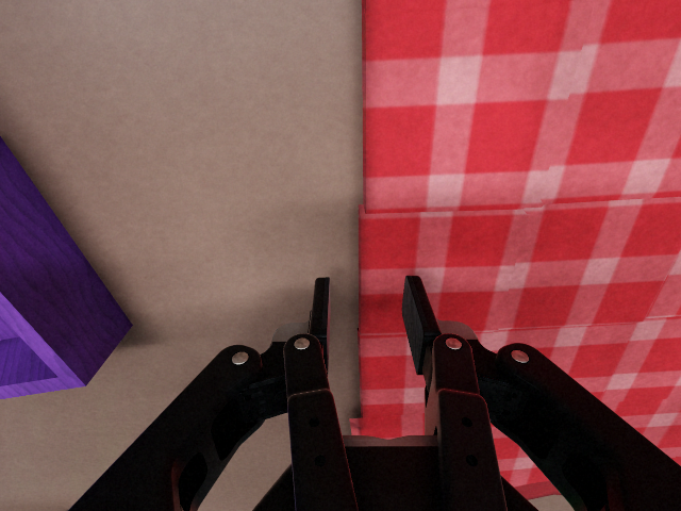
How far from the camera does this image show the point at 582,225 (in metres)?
0.145

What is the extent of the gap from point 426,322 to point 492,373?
2.6 cm

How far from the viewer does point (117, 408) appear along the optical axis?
0.712 feet

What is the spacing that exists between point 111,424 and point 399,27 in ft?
0.924

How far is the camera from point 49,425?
8.91 inches

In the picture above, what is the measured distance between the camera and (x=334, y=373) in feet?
0.657

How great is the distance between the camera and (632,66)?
0.114 m

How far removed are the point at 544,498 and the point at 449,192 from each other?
298 mm

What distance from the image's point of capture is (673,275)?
15.8 cm

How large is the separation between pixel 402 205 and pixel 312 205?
39 mm

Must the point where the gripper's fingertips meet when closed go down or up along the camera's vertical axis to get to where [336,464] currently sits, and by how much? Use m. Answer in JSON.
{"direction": "down", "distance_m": 0.027}

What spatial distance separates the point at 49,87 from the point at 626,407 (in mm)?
336

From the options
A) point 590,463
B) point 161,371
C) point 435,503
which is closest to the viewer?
point 435,503

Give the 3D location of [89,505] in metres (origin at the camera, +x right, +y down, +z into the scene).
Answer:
(-0.051, 0.050, 0.068)

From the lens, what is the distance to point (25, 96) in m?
0.123

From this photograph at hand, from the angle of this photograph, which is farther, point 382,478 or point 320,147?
point 320,147

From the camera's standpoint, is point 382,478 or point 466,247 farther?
point 466,247

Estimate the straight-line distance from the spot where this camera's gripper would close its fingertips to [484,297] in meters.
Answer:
0.061

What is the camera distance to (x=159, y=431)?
3.19 inches

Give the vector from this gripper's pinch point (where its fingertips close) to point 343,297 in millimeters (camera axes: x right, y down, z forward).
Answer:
(-10, 4, 19)

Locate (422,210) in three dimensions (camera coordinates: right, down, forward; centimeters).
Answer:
(3.5, -1.9, 14.2)

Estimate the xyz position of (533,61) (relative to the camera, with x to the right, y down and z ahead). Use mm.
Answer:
(65, -66, 113)

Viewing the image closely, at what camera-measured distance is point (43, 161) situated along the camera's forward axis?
0.445ft

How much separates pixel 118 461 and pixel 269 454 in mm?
197

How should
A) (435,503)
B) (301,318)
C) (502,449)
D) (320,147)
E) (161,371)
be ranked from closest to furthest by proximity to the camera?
(435,503)
(320,147)
(301,318)
(161,371)
(502,449)

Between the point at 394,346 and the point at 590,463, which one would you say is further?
the point at 394,346

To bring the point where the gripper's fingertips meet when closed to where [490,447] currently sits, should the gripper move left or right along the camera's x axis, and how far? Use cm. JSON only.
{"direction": "right", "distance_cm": 2.1}
